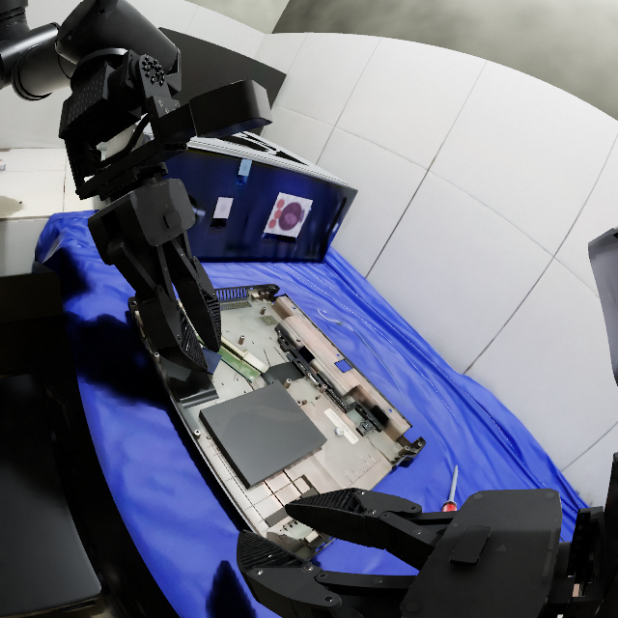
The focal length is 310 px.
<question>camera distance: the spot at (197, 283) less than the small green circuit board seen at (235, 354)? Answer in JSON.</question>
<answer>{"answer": true}</answer>
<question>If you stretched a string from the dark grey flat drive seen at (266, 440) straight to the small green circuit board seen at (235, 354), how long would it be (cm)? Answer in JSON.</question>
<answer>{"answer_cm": 11.8}</answer>
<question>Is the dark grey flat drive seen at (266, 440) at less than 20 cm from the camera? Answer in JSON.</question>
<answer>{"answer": false}</answer>
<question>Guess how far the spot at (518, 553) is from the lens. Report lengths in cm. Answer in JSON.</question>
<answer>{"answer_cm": 6.4}</answer>
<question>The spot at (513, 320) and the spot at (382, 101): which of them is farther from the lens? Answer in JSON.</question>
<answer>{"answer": "spot at (382, 101)"}</answer>
